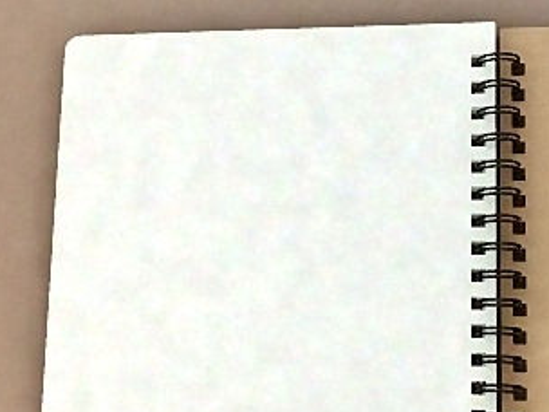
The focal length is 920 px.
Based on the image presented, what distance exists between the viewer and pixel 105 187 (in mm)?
297

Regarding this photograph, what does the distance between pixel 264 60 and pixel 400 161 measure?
55 mm

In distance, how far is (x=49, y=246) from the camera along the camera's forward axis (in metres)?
0.303

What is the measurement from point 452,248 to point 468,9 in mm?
80

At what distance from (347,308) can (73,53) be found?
0.410 ft

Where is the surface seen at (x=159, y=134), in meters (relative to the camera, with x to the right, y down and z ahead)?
(-0.037, -0.023, 0.298)

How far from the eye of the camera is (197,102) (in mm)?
299

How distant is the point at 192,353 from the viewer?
0.281 meters

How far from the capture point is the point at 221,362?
0.279 m

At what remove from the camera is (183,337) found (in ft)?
0.927

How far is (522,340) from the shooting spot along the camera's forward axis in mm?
275

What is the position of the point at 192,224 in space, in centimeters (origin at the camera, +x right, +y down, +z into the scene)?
(-2.6, 0.6, 29.0)

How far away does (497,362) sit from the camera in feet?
0.871

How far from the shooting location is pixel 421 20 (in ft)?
0.999

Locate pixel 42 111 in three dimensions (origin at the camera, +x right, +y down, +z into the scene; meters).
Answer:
(-0.079, -0.032, 0.314)
